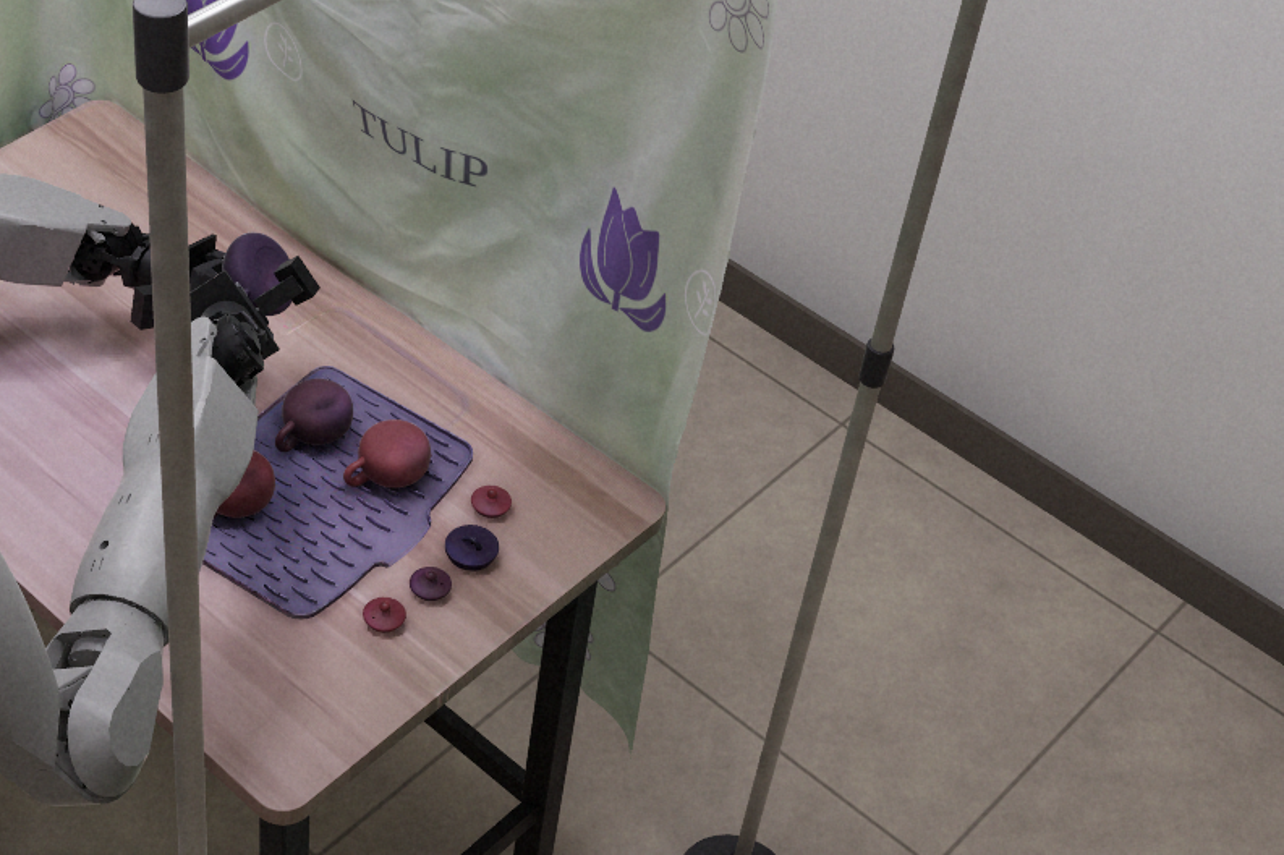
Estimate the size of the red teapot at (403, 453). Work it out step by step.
True span ≈ 8.1 cm
Edge pixels: (357, 453), (430, 453)
Span in the image = 430 − 357 = 73 px
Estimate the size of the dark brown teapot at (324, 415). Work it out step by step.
True span ≈ 8.0 cm
Edge pixels: (282, 415), (352, 415)
Span in the image = 352 − 282 = 70 px
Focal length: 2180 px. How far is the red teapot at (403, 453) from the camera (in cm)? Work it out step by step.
Distance = focal length × true span / span in the image = 2180 × 8.1 / 73 = 241.9 cm
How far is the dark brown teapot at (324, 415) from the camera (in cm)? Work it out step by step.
Distance = focal length × true span / span in the image = 2180 × 8.0 / 70 = 249.1 cm
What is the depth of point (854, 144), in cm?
342.7
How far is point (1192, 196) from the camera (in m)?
3.02
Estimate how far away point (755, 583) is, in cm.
335.0
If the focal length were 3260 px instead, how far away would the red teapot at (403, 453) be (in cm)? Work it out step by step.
Distance = focal length × true span / span in the image = 3260 × 8.1 / 73 = 361.7 cm
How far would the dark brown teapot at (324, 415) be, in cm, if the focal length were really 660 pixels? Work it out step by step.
Distance = focal length × true span / span in the image = 660 × 8.0 / 70 = 75.4 cm
